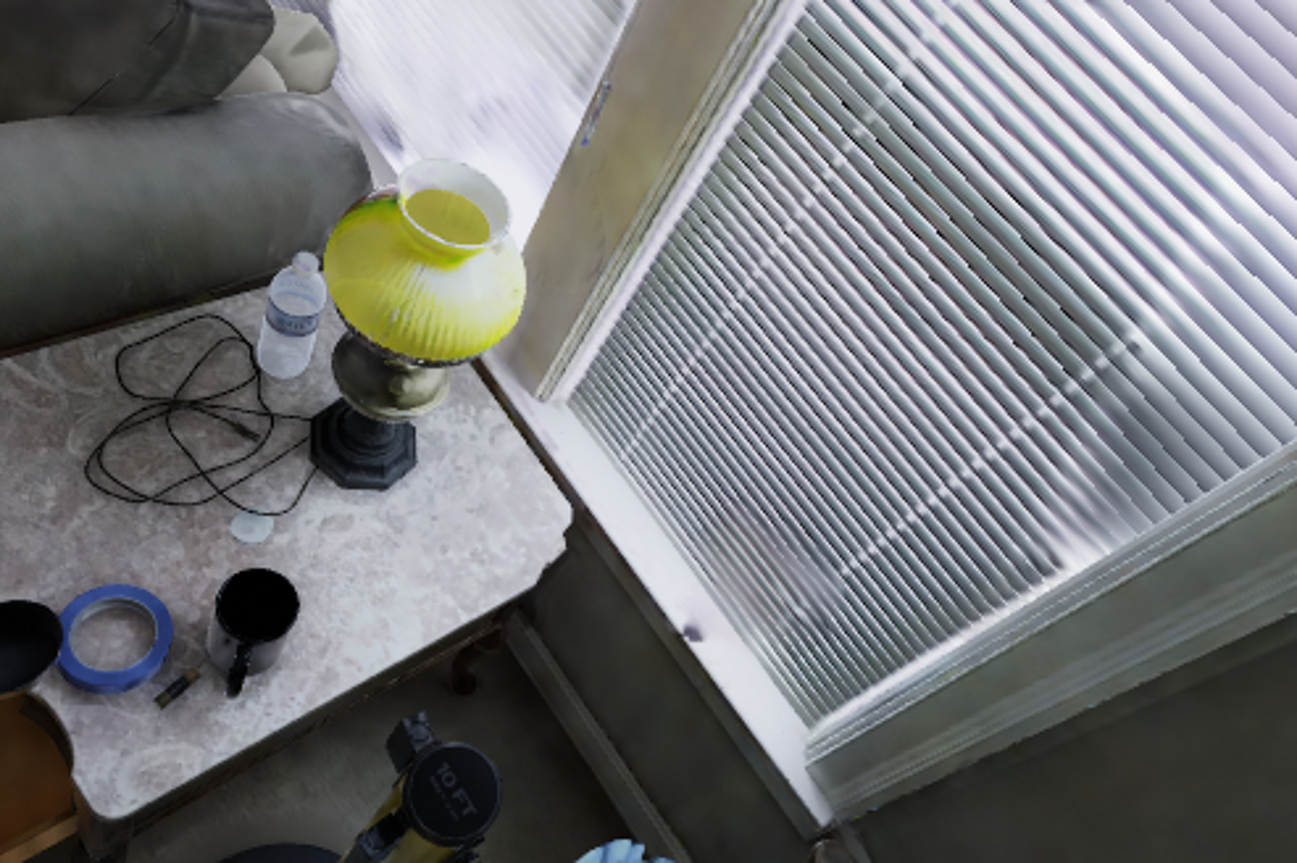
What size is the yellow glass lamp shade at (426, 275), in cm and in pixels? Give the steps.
Physical size ≈ 18.1 cm
Endpoints: (401, 173), (447, 360)
Size in pixels = √((447 − 401)² + (360 − 173)²) = 193 px
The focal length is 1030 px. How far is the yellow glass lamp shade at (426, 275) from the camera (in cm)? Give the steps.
Distance from the camera = focal length × physical size ÷ size in pixels = 1030 × 18.1 ÷ 193 = 96.6 cm
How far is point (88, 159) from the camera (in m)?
1.200
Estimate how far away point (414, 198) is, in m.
1.096
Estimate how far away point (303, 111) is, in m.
1.390
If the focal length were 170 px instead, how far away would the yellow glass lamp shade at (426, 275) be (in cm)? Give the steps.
Distance from the camera = focal length × physical size ÷ size in pixels = 170 × 18.1 ÷ 193 = 15.9 cm
